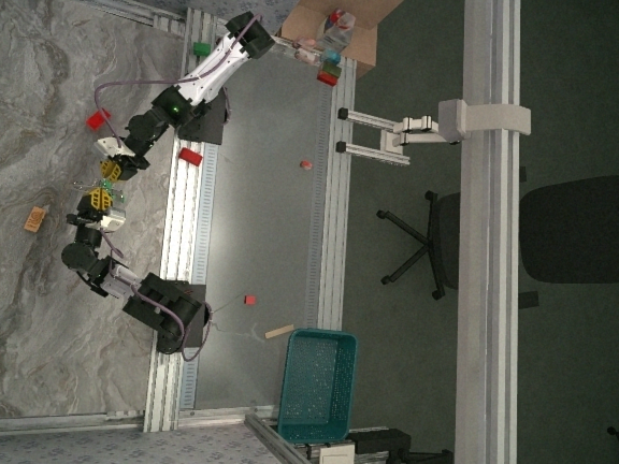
farther from camera: pixel (70,354) than the teal basket seen at (316,336)?
no

how much further is pixel (335,3) than pixel (514,112) from the cam
about 1.01 m

Is the distance from the camera to pixel (433,130) greater than the distance to pixel (71,207)?
yes

Depth comparison between pixel (578,257) and pixel (125,172): which is farther?
pixel (578,257)

Calculate the distance from pixel (125,172) to the teal basket seen at (316,336).
about 0.76 m

How distant is pixel (70,354) from pixel (71,207)?
about 0.38 m

